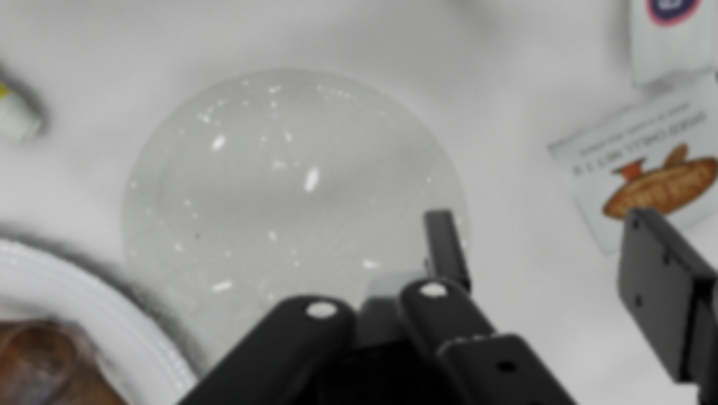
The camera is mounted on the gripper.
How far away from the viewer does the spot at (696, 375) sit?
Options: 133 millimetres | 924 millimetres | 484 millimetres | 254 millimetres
133 millimetres

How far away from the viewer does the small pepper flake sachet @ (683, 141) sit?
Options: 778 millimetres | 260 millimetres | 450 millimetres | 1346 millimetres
260 millimetres

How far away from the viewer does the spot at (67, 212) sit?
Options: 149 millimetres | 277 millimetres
277 millimetres

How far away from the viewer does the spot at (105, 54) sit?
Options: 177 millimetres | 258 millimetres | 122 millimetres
258 millimetres

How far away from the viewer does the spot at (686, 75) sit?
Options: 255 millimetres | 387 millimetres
255 millimetres

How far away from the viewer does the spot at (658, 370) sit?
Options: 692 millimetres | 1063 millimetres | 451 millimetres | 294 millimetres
294 millimetres

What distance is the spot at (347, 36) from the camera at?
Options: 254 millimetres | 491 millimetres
254 millimetres

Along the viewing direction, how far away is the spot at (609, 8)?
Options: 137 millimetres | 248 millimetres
248 millimetres

